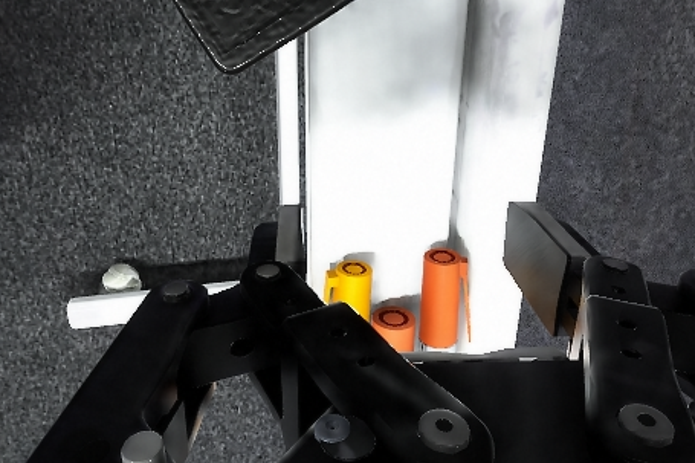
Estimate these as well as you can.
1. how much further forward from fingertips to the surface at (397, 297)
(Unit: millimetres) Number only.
64
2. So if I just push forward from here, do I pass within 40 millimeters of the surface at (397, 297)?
no
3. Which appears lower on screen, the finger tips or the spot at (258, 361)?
the spot at (258, 361)
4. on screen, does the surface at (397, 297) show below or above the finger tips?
below
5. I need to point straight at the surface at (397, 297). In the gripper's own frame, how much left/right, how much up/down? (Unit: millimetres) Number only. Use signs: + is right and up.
(11, -67)
